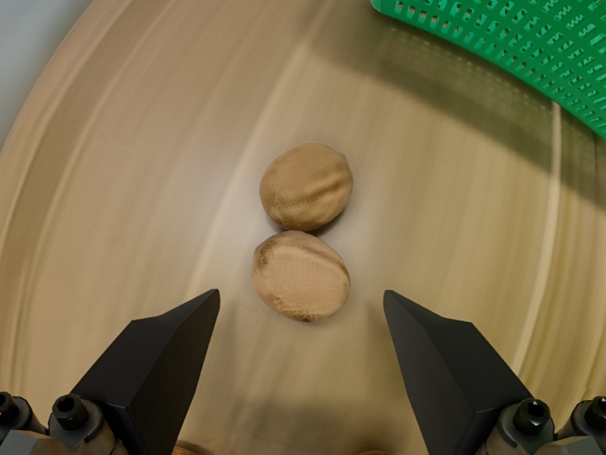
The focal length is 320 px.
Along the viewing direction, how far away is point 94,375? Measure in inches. Its depth is about 1.7 inches.
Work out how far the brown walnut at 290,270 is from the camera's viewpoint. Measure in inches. 3.9 inches or so.
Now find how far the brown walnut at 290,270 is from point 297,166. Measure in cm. My estimate is 3.4 centimeters.
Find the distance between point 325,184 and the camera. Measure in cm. Somewhere near 10.4 centimeters.
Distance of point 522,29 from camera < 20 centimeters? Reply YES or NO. YES
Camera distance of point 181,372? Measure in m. Its depth is about 0.060 meters.
